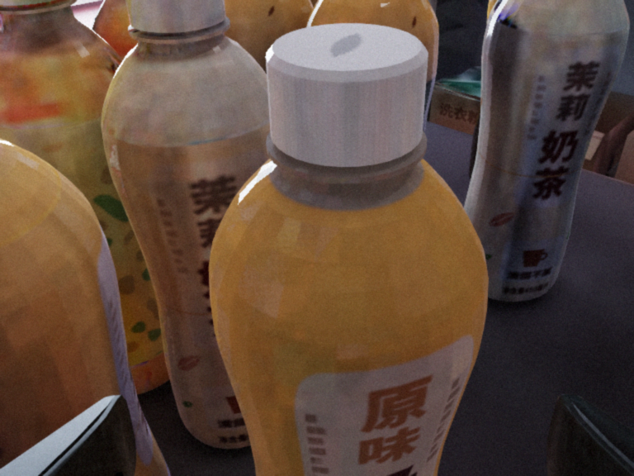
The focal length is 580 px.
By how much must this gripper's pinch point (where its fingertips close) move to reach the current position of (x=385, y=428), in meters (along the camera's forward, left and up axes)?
(0.029, -0.012, -0.009)

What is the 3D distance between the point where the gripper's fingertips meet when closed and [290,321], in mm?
23

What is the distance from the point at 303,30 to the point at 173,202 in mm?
93

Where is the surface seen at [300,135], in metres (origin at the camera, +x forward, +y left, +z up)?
(0.106, 0.003, 0.019)

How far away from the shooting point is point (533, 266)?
34.0 cm

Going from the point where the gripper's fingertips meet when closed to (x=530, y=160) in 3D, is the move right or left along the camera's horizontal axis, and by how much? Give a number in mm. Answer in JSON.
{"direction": "right", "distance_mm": 108}

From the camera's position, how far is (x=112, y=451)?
8.8 centimetres

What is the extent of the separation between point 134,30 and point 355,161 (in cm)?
11.7

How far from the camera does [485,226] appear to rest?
33.7cm

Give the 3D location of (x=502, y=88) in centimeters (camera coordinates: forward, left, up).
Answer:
(29.0, -9.2, 7.5)

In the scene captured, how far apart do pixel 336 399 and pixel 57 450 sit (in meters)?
0.056

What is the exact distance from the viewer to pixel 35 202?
0.132 meters

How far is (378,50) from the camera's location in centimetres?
10.6

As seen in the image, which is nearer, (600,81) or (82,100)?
(82,100)

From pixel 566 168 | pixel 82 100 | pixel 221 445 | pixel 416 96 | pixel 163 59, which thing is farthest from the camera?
pixel 566 168

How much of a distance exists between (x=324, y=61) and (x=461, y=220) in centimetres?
4.5

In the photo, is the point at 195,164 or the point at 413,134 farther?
the point at 195,164

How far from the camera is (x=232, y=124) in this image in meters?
0.186

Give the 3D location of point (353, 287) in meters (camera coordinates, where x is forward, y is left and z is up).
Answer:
(0.110, -0.007, -0.009)

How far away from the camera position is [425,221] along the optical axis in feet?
0.376

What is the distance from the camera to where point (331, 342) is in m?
0.111

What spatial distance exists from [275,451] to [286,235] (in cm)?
5.9

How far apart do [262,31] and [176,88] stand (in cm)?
13.5

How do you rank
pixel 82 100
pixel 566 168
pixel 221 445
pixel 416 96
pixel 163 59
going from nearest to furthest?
pixel 416 96 → pixel 163 59 → pixel 82 100 → pixel 221 445 → pixel 566 168

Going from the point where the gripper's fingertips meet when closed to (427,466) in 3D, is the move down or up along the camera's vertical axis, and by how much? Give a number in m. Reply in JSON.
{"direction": "down", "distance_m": 0.028}

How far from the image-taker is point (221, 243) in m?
0.128
